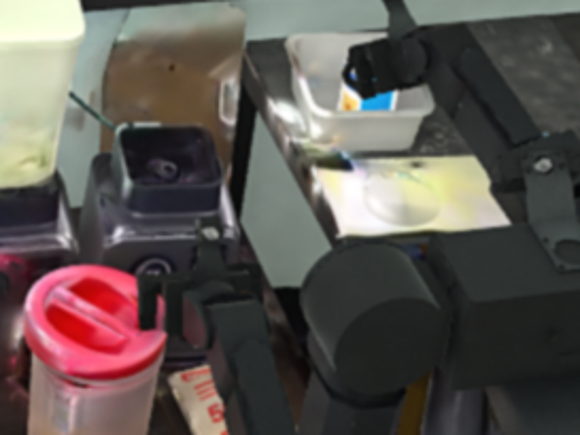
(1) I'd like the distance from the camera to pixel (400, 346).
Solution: Roughly 2.89 m.
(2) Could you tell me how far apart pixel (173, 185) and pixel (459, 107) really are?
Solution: Roughly 0.36 m.
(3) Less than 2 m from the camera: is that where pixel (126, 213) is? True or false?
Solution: False.
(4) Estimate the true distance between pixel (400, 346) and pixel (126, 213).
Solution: Roughly 0.76 m.
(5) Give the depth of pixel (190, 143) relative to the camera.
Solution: Roughly 3.66 m.
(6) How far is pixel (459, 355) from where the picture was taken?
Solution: Roughly 2.90 m.
